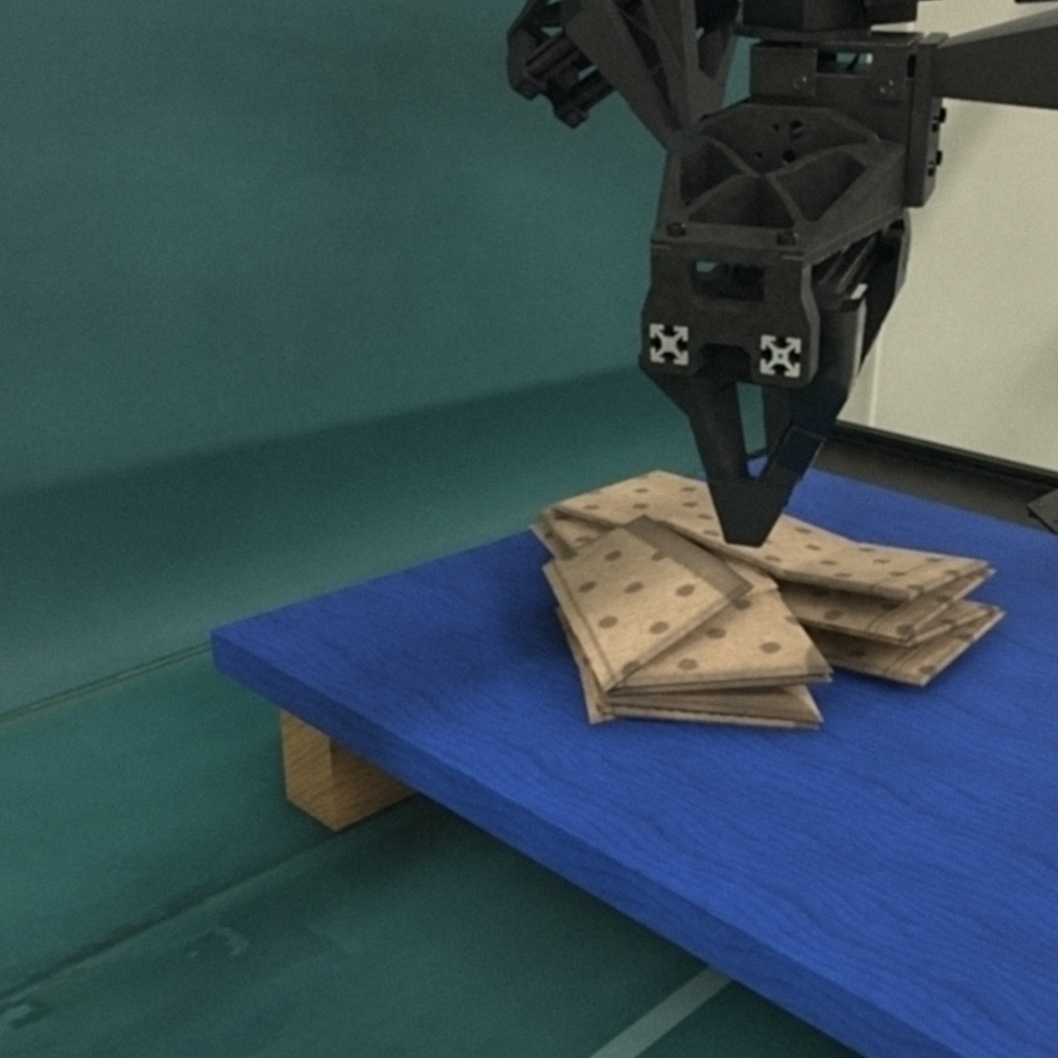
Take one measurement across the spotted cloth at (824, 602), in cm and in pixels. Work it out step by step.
Physical size ≈ 20.7 cm
Edge pixels: (556, 595), (1000, 608)
Size in pixels = sqrt((1000 - 556)^2 + (608 - 595)^2) = 444 px
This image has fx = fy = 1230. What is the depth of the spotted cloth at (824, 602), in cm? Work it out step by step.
Distance from the camera = focal length * physical size / size in pixels = 1230 * 20.7 / 444 = 57.3 cm
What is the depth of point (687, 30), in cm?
52.1
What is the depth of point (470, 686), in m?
0.525
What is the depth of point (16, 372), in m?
0.634
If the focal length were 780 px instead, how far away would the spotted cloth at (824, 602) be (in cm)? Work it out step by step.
Distance from the camera = focal length * physical size / size in pixels = 780 * 20.7 / 444 = 36.4 cm
